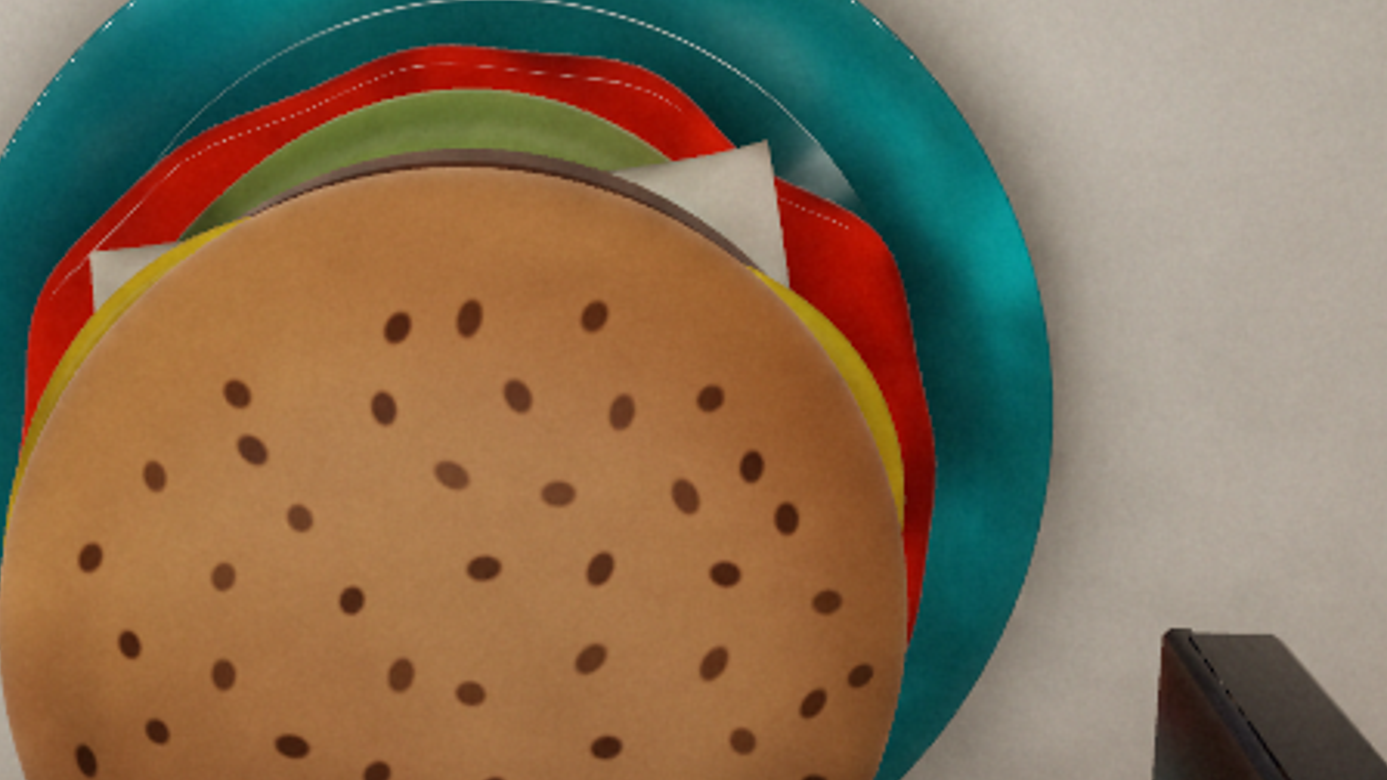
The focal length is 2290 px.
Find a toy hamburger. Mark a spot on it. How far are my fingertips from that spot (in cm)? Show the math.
Where the fingertips would meet: pixel (496, 723), depth ~ 14.8 cm
Toy hamburger: pixel (636, 577), depth ~ 15.0 cm
Forward = object depth - fingertip depth = 15.0 - 14.8 = 0.2 cm
Right of the fingertips ~ 0.9 cm
Down from the fingertips ~ -0.9 cm
Distance = sqrt(forward**2 + right**2 + down**2) = sqrt(0.2**2 + 0.9**2 + (-0.9)**2) = 1.3 cm
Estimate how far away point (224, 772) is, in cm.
15.3
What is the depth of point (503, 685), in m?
0.150
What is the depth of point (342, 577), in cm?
14.9
